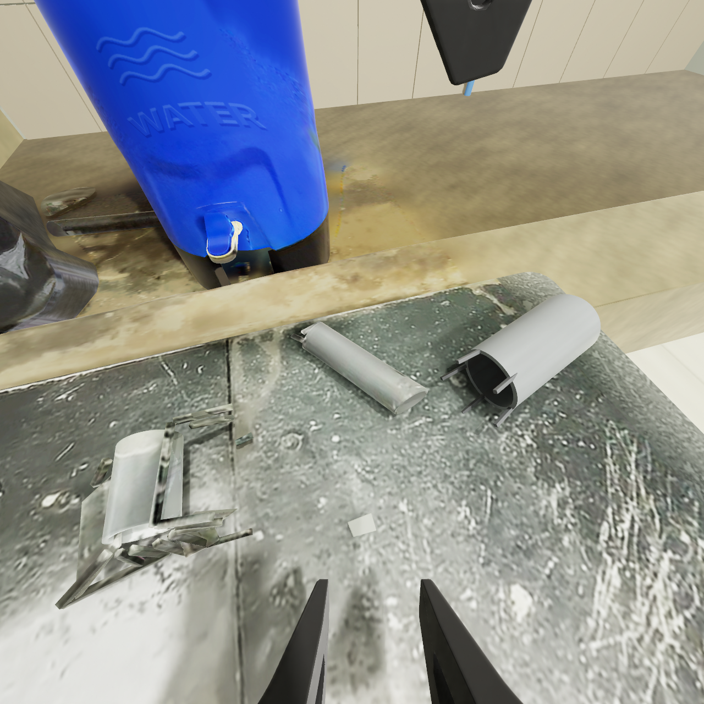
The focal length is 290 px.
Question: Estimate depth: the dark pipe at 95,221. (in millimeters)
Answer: 562

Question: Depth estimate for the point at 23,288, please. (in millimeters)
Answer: 366

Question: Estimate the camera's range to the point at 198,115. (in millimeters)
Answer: 273

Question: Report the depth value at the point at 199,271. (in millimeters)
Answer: 443

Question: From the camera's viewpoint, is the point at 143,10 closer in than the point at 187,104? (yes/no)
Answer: Yes

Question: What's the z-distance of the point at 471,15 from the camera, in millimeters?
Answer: 75

